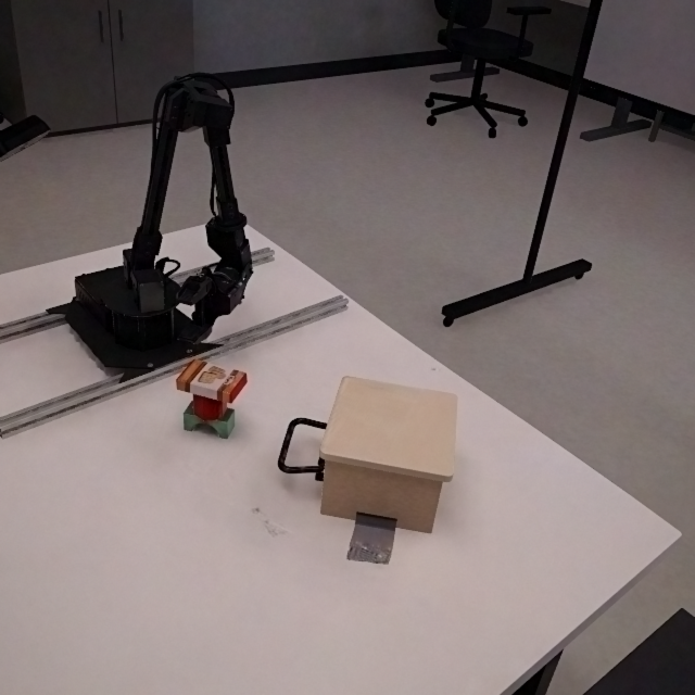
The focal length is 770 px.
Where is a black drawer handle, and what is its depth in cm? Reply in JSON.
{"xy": [319, 467], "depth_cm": 91.5}
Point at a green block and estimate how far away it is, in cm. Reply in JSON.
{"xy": [191, 420], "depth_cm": 100.6}
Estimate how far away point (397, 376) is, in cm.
116.5
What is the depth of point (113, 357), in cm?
109.7
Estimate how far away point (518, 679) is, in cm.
76.0
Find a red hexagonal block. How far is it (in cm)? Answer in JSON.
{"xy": [206, 407], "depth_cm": 97.9}
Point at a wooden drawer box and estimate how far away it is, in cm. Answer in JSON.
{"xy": [404, 446], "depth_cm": 87.1}
